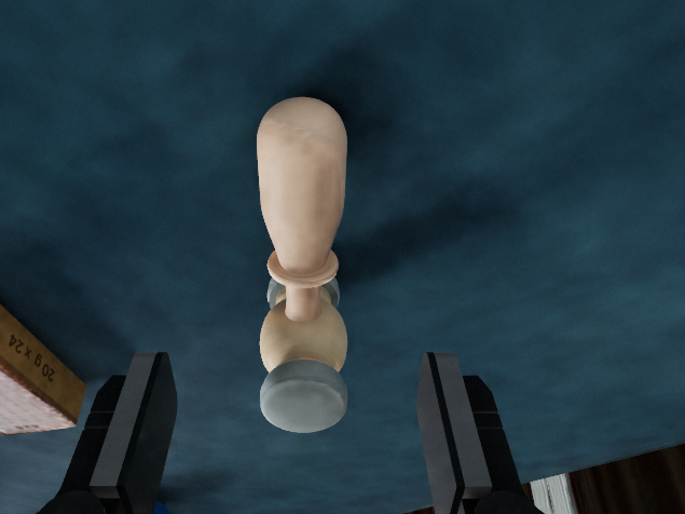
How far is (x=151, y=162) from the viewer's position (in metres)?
0.22

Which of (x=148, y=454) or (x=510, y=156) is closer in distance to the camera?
(x=148, y=454)

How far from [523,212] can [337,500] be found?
0.39 m

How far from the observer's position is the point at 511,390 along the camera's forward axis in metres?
0.37

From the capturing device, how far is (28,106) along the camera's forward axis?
0.666 feet

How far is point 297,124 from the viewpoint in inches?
7.23

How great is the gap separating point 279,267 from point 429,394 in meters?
0.10

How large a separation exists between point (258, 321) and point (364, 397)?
107mm

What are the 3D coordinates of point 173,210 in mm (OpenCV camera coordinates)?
(-69, -19, 244)

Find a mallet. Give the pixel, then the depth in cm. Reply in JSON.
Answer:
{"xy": [309, 375], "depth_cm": 21.4}

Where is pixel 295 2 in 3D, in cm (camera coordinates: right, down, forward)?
(-1.4, -7.4, 17.8)

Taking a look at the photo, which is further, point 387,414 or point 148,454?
point 387,414

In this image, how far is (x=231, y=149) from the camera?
220mm

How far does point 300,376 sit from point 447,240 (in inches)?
3.63

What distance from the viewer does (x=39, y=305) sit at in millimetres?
294

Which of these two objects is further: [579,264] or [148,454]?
[579,264]

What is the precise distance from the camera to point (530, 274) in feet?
0.93

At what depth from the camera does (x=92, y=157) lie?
0.22 m
